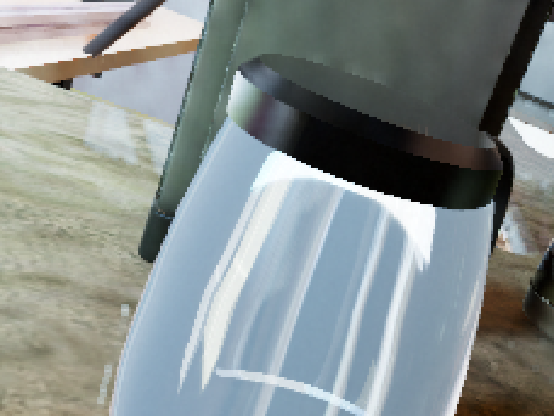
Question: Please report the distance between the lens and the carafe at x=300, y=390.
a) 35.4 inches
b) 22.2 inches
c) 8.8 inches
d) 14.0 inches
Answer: c

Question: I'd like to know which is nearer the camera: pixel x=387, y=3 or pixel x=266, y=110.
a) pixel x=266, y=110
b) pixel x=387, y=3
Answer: a

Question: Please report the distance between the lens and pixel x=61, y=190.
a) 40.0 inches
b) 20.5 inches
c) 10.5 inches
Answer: b

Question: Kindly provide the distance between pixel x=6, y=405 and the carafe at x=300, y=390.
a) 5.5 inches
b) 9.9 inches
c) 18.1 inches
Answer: a

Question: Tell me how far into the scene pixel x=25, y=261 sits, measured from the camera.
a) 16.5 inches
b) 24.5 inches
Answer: a

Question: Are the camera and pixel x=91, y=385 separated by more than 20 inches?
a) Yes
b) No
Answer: b

